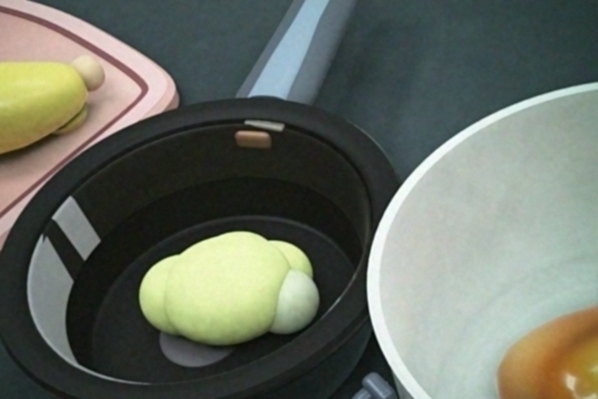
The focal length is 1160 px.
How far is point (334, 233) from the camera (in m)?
0.34
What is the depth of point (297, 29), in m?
0.37
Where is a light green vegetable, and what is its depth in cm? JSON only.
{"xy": [200, 298], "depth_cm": 30.5}
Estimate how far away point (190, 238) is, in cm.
35.7
